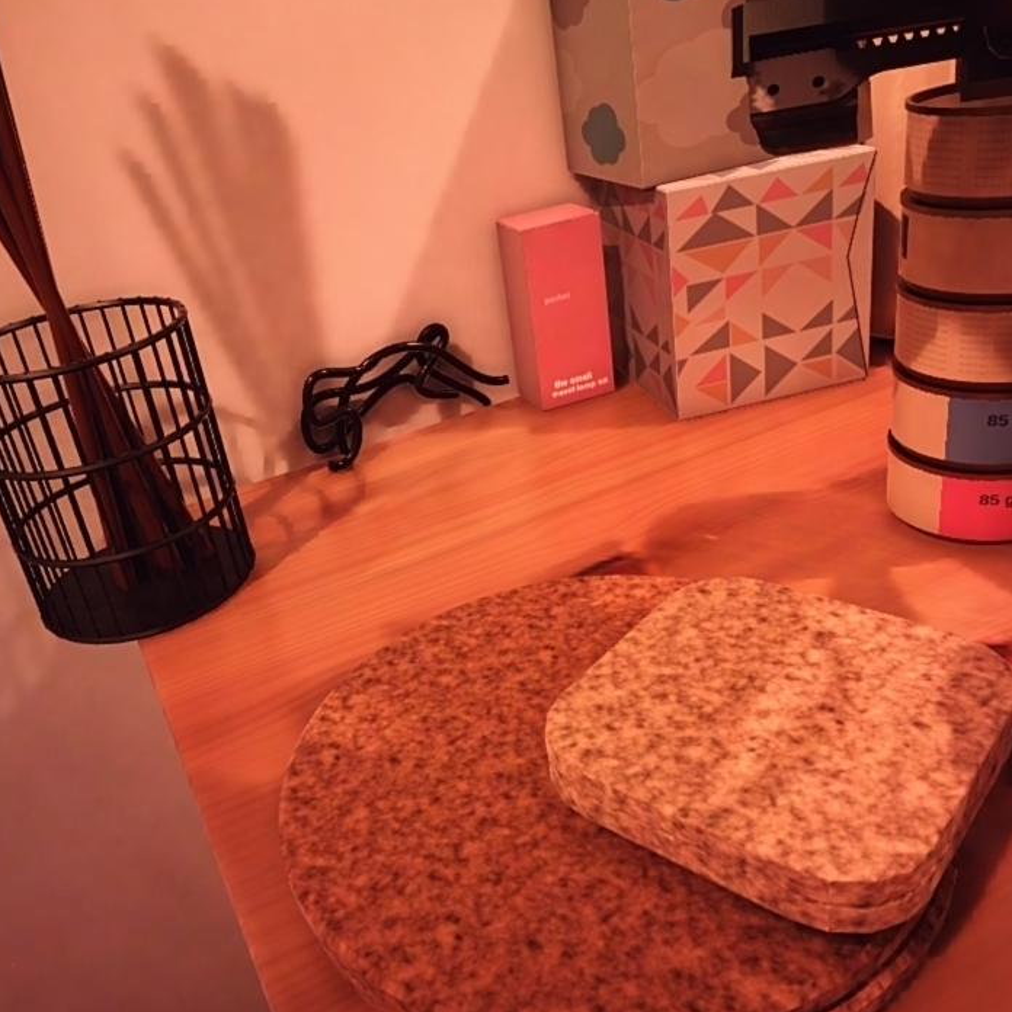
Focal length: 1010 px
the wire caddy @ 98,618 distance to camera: 44.1 cm
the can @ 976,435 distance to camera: 37.2 cm
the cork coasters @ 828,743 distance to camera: 24.8 cm
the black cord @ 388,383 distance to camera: 56.6 cm
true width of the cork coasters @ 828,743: 10.0 cm
